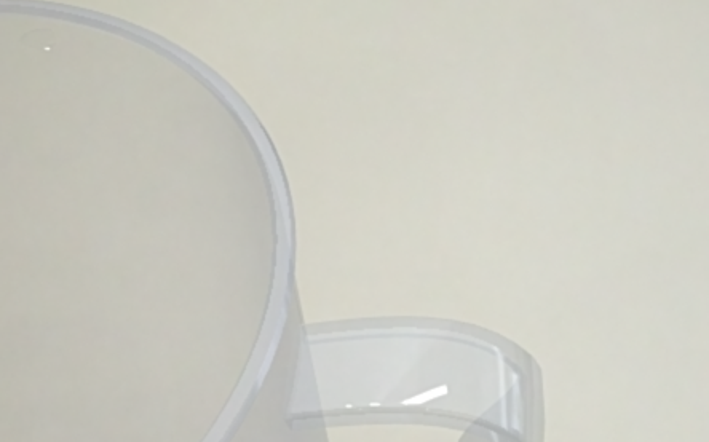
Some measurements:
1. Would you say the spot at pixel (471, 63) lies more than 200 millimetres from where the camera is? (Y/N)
Y
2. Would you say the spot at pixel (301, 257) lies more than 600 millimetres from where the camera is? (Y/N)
N
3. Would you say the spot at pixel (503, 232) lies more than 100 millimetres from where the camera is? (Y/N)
Y
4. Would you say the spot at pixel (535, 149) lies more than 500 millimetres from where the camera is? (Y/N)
N
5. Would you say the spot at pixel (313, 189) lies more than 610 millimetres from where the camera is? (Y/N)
N
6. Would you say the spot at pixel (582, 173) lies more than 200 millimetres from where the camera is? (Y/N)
Y
